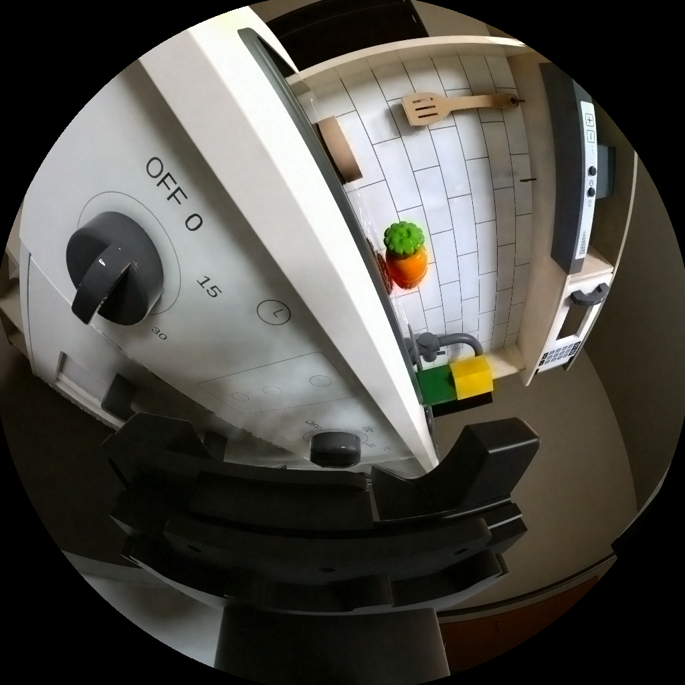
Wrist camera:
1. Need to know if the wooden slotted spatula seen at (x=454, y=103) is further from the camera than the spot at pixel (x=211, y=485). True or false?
True
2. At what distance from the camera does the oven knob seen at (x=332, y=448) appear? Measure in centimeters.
15.5 cm
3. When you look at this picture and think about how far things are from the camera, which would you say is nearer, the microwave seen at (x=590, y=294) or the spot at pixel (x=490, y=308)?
The microwave seen at (x=590, y=294)
